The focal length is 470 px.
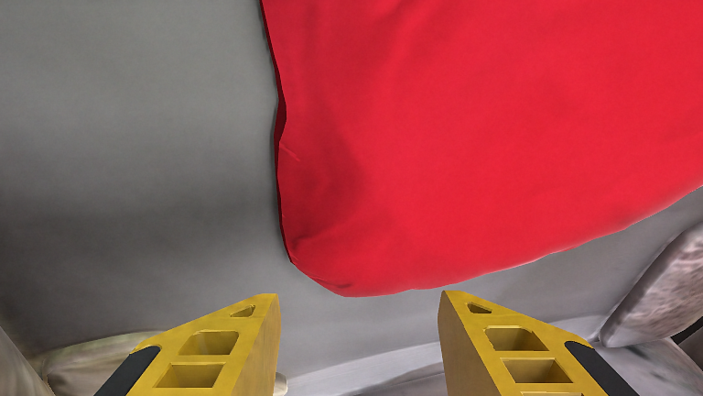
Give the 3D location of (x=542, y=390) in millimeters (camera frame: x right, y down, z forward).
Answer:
(35, 35, 87)

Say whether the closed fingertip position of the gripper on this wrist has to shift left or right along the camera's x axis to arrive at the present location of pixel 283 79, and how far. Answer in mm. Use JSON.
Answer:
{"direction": "left", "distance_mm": 23}

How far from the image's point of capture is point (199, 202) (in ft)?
0.64

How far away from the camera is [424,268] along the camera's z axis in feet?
0.72

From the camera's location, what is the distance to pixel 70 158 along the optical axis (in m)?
0.17

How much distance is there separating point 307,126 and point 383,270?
8.7 cm

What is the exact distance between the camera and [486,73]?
0.15m

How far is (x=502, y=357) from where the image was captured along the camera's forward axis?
9.7cm

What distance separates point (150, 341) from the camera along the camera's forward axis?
104mm

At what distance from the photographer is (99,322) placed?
0.24m

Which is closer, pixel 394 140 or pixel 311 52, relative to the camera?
pixel 311 52

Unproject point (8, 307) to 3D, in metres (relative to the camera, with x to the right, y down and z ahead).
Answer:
(-0.155, 0.050, 0.214)

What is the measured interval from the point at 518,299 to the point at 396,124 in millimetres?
214

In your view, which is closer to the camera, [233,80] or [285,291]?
[233,80]

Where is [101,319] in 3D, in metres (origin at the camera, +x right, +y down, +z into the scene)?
(-0.125, 0.060, 0.235)

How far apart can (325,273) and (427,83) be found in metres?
0.10

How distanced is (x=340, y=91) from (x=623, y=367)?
0.35 meters

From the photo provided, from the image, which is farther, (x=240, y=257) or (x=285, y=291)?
(x=285, y=291)

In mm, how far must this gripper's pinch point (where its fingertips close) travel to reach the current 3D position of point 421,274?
97

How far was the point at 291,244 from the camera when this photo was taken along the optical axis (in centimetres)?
21.2

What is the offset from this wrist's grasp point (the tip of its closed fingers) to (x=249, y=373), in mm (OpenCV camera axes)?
(-24, 6, -33)

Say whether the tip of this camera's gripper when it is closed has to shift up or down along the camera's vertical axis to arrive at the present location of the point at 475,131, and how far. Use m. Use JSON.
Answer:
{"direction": "up", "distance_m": 0.054}

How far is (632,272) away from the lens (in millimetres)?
330

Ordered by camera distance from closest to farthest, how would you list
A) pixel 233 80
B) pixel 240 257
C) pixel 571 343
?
pixel 571 343, pixel 233 80, pixel 240 257

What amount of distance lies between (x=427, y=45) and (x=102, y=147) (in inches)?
4.55

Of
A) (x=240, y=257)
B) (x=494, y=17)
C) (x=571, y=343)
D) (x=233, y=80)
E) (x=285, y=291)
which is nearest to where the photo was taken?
(x=571, y=343)

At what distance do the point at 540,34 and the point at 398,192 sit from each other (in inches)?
2.81
